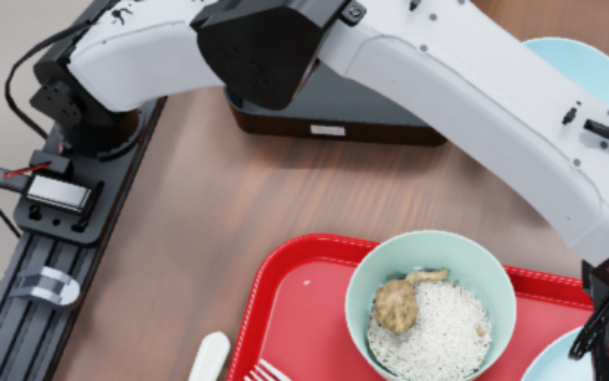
> I want to know how far the brown food waste @ [392, 302] is from the camera. In inches, please. Return JSON.
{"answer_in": 40.5}
> Would point [392, 342] be more than 80 inches from the camera in this shot? Return JSON.
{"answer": false}
> How far do you reckon the brown food waste @ [392, 302] is from the light green bowl @ [394, 262]? In inches, please. Return JSON.
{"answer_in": 1.5}
> How far does the camera sit from point [249, 24]? In inches, please. Return JSON.
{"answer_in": 29.0}
